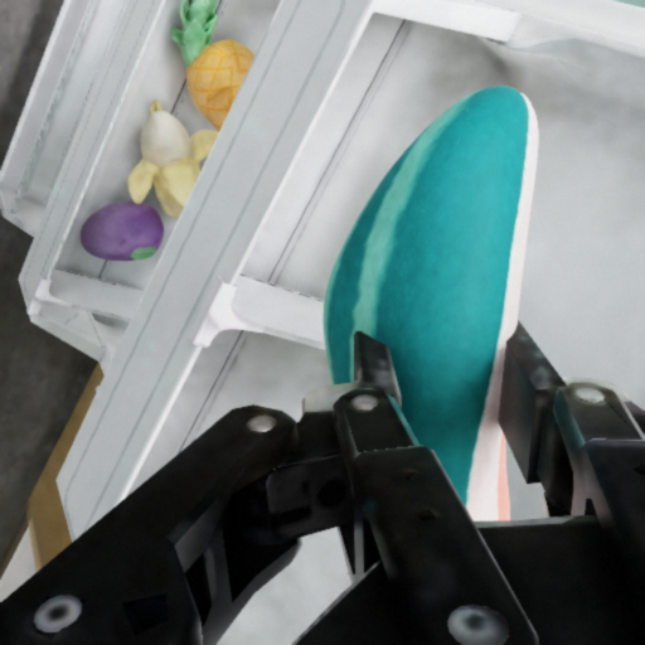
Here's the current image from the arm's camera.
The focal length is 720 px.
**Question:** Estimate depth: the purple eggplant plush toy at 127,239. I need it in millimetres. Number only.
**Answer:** 736

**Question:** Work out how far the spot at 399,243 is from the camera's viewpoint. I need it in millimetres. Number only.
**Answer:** 155

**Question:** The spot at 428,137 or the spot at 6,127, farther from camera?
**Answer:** spot at 6,127

